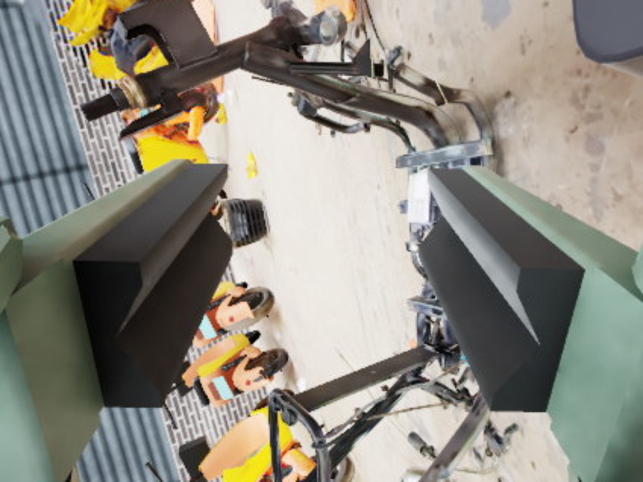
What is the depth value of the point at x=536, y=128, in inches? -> 26.5in
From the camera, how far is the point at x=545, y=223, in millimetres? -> 62mm
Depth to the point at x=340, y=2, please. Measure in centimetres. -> 105.7cm
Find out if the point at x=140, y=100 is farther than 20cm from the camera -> yes
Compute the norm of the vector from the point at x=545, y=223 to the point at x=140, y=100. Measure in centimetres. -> 61.2cm
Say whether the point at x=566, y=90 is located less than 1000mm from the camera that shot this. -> yes
